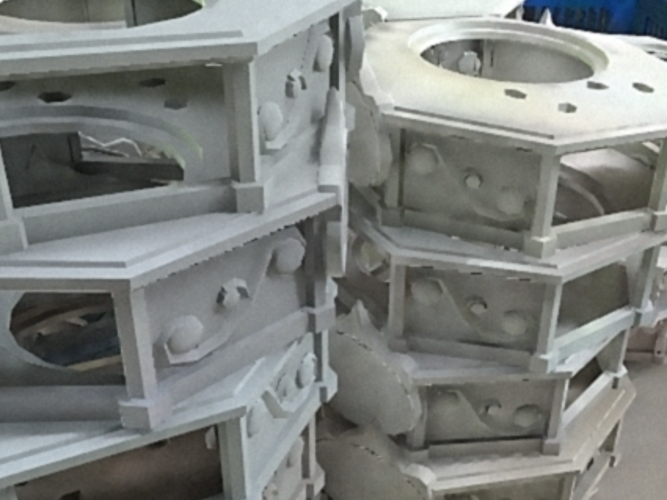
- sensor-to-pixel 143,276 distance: 157 millimeters
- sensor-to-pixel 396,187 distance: 237 millimeters
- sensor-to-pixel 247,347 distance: 187 millimeters
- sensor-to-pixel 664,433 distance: 368 millimeters
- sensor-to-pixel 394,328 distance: 247 millimeters
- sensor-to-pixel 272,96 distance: 177 millimeters
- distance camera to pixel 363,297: 266 millimeters
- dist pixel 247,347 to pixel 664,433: 260 millimeters
